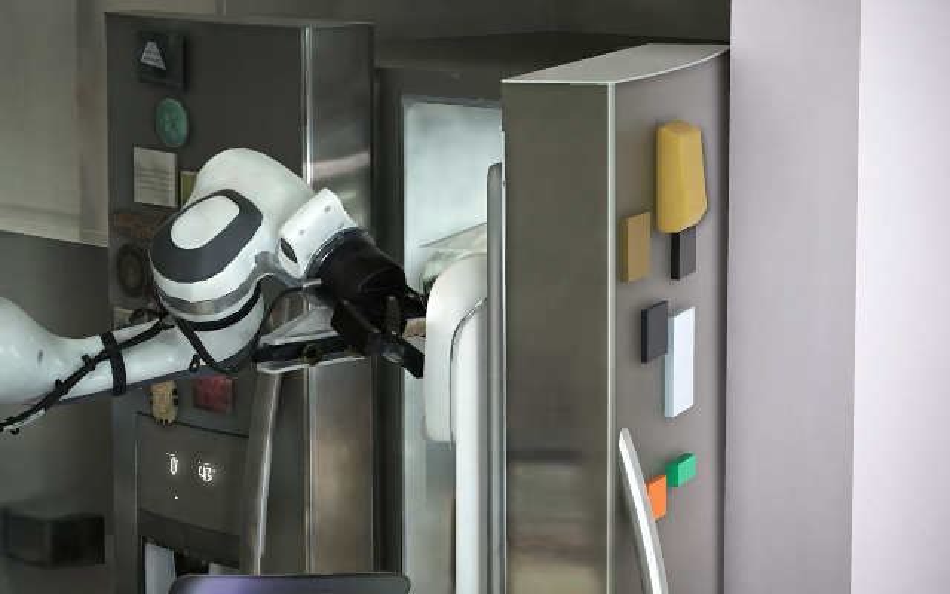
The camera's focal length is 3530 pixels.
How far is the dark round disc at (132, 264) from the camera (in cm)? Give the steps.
Physical size ≈ 6.4 cm
Edge pixels: (132, 243), (132, 298)
Apparent size = 298 − 243 = 55 px
Depth = focal length × physical size ÷ apparent size = 3530 × 6.4 ÷ 55 = 410.8 cm
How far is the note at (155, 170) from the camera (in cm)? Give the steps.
Physical size ≈ 6.2 cm
Edge pixels: (155, 150), (155, 204)
Apparent size = 204 − 150 = 54 px
Depth = focal length × physical size ÷ apparent size = 3530 × 6.2 ÷ 54 = 405.3 cm
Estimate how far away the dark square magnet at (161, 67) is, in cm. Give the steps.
Physical size ≈ 6.2 cm
Edge pixels: (161, 32), (161, 87)
Apparent size = 87 − 32 = 55 px
Depth = focal length × physical size ÷ apparent size = 3530 × 6.2 ÷ 55 = 397.9 cm
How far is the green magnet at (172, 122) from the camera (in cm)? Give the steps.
Physical size ≈ 5.3 cm
Edge pixels: (172, 99), (172, 147)
Apparent size = 147 − 99 = 48 px
Depth = focal length × physical size ÷ apparent size = 3530 × 5.3 ÷ 48 = 389.8 cm
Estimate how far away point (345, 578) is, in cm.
277.3
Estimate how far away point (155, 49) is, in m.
3.983
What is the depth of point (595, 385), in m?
3.042
